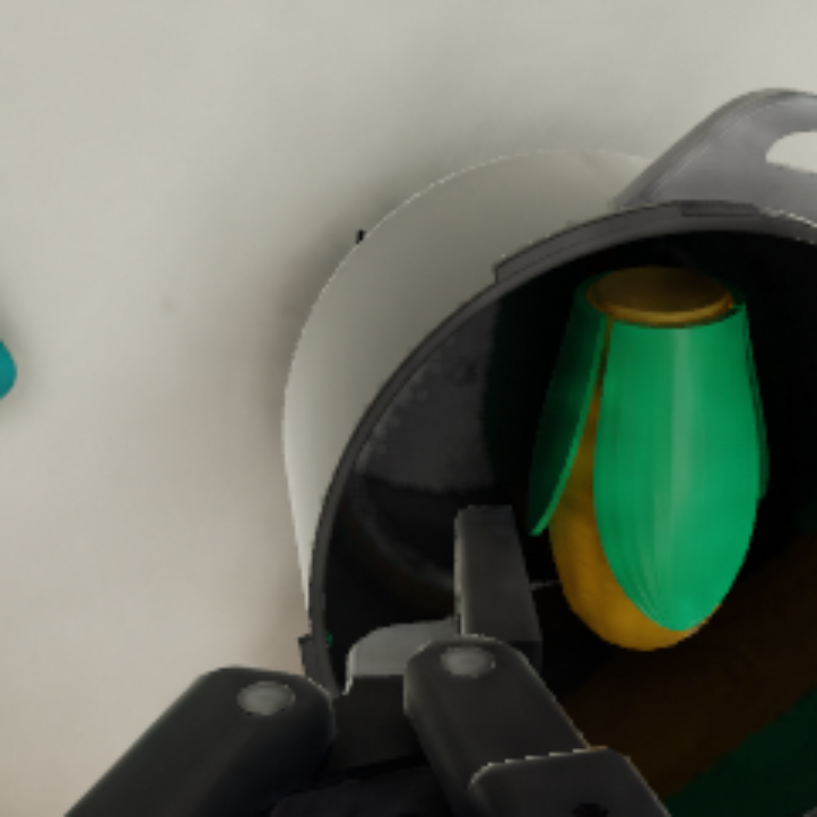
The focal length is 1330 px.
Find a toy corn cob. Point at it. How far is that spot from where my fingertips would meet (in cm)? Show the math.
Where the fingertips would meet: pixel (666, 569), depth: about 16.9 cm
Toy corn cob: pixel (672, 411), depth: about 23.6 cm
Forward = object depth - fingertip depth = 23.6 - 16.9 = 6.7 cm
Right of the fingertips: about 1.6 cm
Down from the fingertips: about -2.0 cm
Straight-line distance = sqrt(forward^2 + right^2 + down^2) = sqrt(6.7^2 + 1.6^2 + (-2.0)^2) = 7.2 cm
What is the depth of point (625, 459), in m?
0.24
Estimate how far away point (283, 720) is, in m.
0.11
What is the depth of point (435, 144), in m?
0.27
